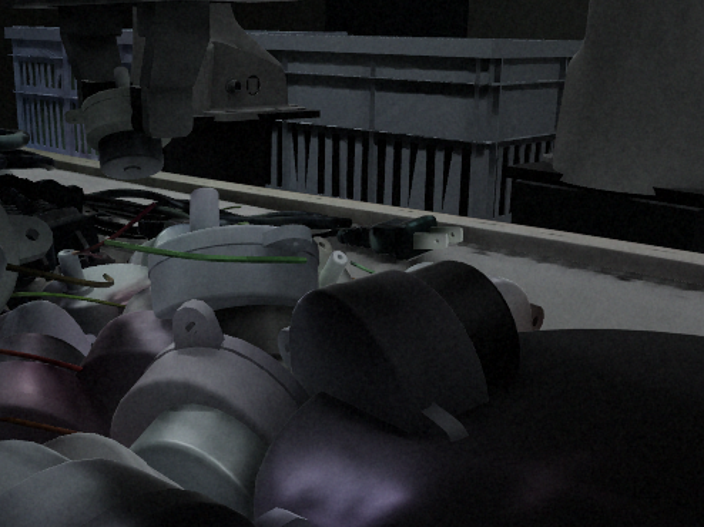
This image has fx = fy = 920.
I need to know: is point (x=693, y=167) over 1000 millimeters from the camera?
No

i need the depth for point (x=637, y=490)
100 millimeters

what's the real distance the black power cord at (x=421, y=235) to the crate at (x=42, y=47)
1686 millimeters

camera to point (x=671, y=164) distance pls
599 millimeters

